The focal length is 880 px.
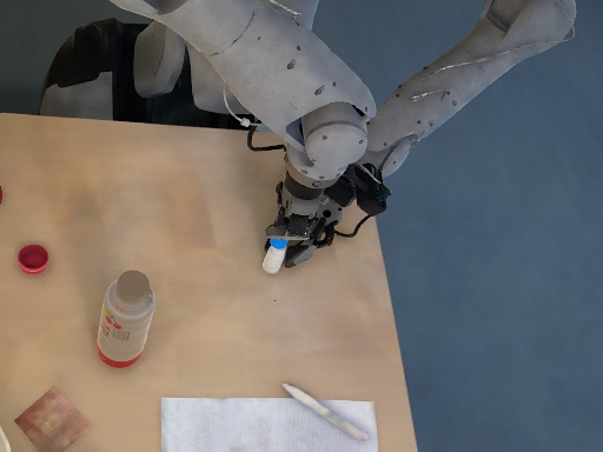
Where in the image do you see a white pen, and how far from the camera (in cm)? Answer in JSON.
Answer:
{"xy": [336, 420], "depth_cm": 121.1}

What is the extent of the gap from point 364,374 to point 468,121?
1562mm

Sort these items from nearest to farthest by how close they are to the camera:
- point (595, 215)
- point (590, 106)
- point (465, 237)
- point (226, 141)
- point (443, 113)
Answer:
point (443, 113) → point (226, 141) → point (465, 237) → point (595, 215) → point (590, 106)

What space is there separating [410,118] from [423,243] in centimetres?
107.3

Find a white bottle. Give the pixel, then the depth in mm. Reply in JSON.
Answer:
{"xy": [131, 294], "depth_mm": 1042}

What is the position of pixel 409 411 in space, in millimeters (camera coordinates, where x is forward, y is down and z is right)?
(1261, 266, 154)

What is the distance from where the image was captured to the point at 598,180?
2691 mm

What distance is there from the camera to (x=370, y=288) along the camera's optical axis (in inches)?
53.51

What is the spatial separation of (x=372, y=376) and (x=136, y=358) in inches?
13.49

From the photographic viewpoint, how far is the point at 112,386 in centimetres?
116.7

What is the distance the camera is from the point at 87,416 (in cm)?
113.7

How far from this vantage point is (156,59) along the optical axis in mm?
1521

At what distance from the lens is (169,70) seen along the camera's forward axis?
1.458 metres

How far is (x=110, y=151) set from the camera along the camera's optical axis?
4.505ft

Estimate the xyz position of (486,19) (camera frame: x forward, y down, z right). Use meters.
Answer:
(1.363, -0.320, 0.287)

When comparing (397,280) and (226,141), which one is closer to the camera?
(226,141)

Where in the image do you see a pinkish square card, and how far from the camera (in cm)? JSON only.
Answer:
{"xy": [40, 421], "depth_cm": 111.6}

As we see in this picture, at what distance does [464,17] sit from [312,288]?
1.882 m

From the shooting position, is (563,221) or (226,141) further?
(563,221)

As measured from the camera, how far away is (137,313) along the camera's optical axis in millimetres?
1063

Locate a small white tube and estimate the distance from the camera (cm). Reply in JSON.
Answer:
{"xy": [272, 259], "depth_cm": 129.5}
